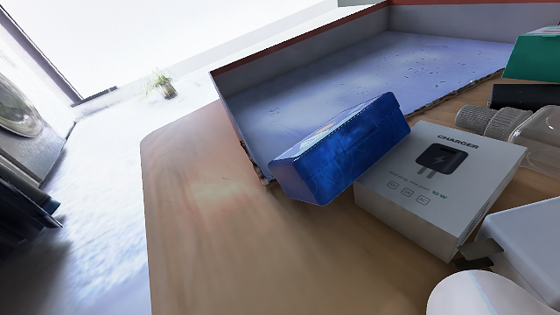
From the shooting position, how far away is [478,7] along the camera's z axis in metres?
0.262

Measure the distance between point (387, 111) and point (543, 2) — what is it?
233 mm

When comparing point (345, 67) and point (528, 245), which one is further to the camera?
point (345, 67)

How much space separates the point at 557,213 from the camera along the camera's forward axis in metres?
0.091

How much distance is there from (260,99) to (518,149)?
0.870ft

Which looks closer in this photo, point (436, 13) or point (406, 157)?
point (406, 157)

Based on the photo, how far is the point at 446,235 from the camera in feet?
0.327

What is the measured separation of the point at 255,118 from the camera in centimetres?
27.9

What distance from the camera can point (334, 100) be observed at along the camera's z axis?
0.852 feet

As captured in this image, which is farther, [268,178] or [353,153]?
[268,178]

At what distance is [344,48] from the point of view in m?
0.385

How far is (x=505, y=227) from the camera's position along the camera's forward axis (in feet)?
0.303

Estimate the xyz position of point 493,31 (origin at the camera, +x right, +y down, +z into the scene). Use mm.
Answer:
(245, -145, 257)

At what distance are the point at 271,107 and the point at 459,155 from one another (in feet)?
0.685

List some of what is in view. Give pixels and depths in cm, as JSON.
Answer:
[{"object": "potted plant", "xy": [167, 90], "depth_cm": 171.9}, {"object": "white charger box", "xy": [452, 167], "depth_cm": 12.2}, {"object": "blue box", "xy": [307, 163], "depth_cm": 11.7}]

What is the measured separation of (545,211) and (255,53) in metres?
0.336

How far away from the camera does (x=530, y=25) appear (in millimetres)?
228

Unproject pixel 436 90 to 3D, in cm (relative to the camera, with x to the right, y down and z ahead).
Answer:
(15.3, -6.5, 22.0)
